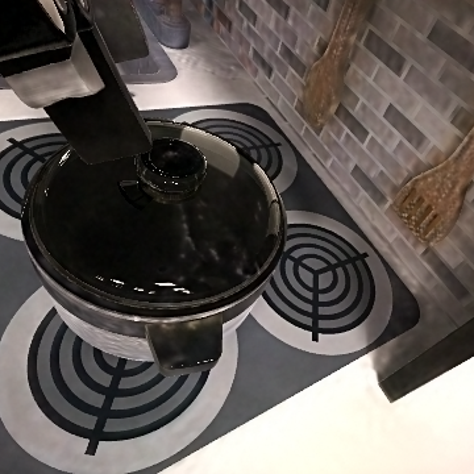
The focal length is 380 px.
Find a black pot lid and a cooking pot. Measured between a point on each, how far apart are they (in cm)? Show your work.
Black pot lid: pixel (221, 237), depth ≈ 16.3 cm
Cooking pot: pixel (171, 342), depth ≈ 14.9 cm
Offset in the image plane ≈ 4.5 cm
Depth offset = 16.3 - 14.9 = 1.4 cm
Distance = sqrt(offset in the image plane^2 + depth offset^2) = sqrt(4.5^2 + 1.4^2) = 4.7 cm
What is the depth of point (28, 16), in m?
0.061
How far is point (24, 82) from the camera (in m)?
0.084
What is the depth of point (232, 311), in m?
0.169
